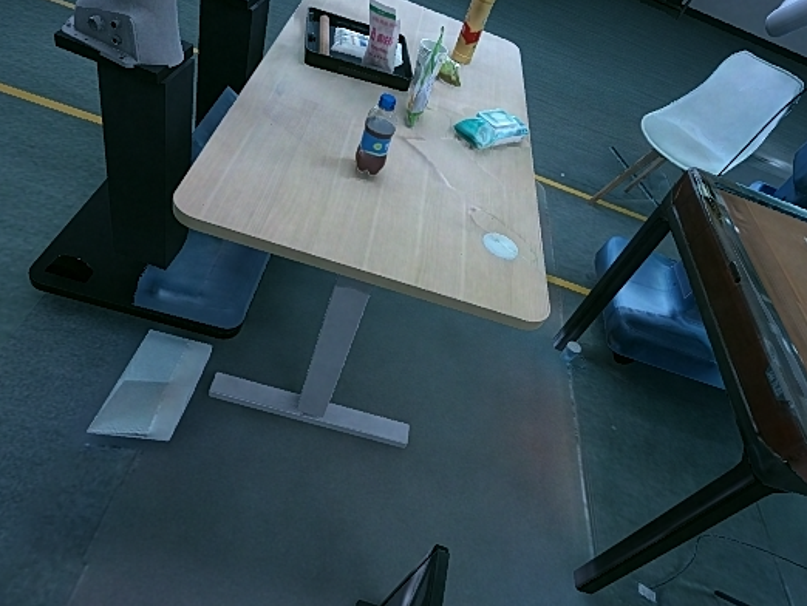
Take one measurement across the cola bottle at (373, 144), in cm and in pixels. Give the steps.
Real size ≈ 12.5 cm
Edge pixels: (366, 171), (384, 110)
Apparent size = √((384 - 366)² + (171 - 110)²) = 64 px
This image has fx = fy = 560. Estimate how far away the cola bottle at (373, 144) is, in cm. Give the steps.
Distance = focal length × real size / apparent size = 560 × 12.5 / 64 = 109.4 cm
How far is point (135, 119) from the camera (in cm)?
120.7
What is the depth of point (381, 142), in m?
1.09
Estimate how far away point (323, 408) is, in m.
1.57
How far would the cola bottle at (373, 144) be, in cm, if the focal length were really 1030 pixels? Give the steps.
Distance = focal length × real size / apparent size = 1030 × 12.5 / 64 = 201.2 cm
